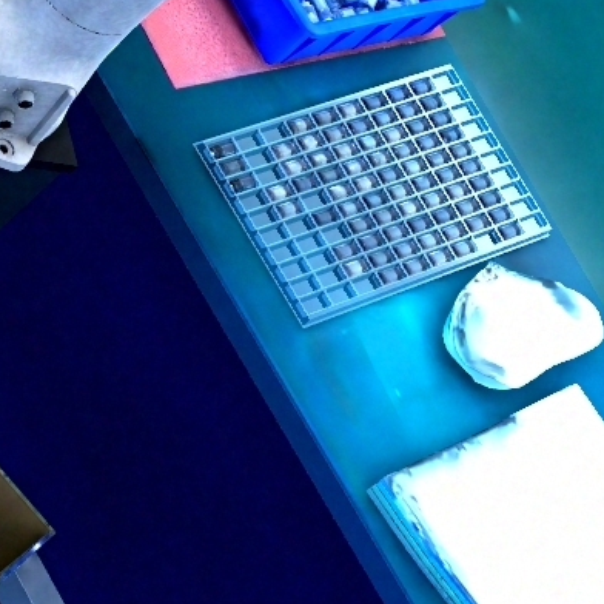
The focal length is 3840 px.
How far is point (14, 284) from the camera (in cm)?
401.2
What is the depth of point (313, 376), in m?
3.089
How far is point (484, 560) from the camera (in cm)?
307.0
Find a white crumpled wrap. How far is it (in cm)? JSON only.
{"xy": [516, 313], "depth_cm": 320.7}
